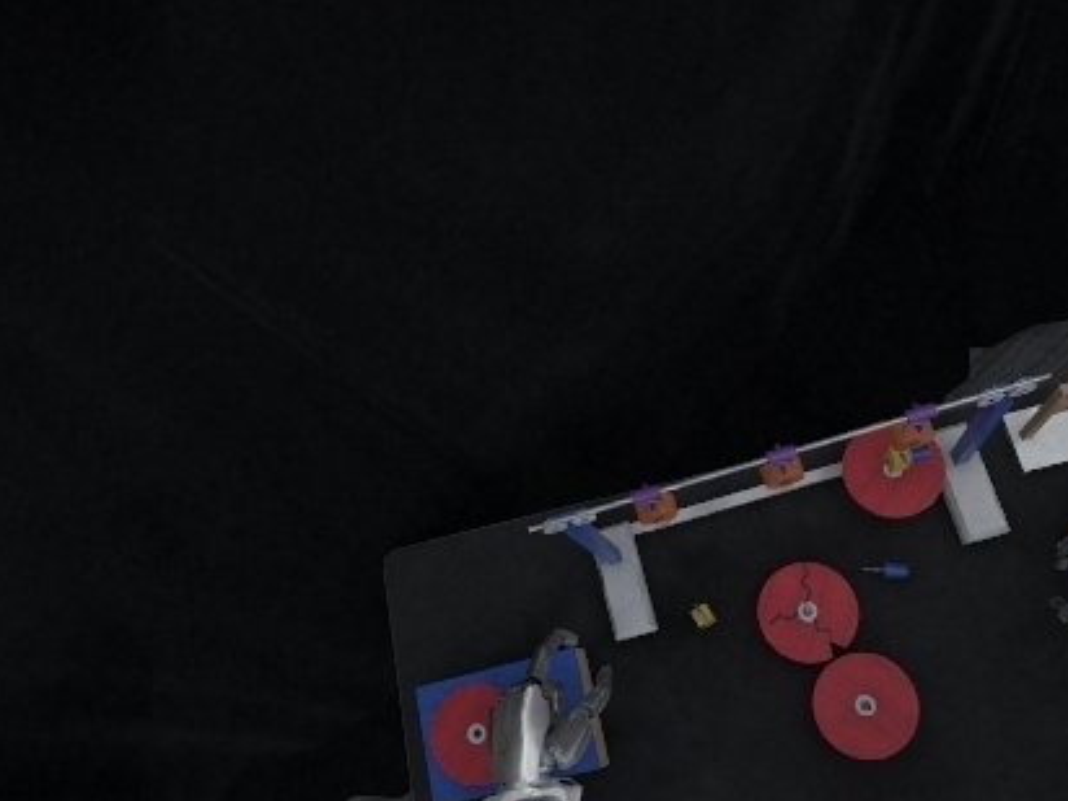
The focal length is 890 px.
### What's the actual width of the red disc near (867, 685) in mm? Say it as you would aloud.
One hundred twenty-one millimetres

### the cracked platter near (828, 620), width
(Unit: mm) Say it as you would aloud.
One hundred twenty-three millimetres

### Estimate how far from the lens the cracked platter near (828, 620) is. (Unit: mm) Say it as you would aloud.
One thousand one hundred eighteen millimetres

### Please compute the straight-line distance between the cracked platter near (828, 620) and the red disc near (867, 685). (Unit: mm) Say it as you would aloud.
Eighty-eight millimetres

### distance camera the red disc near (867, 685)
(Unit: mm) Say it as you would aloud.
One thousand eighty-eight millimetres

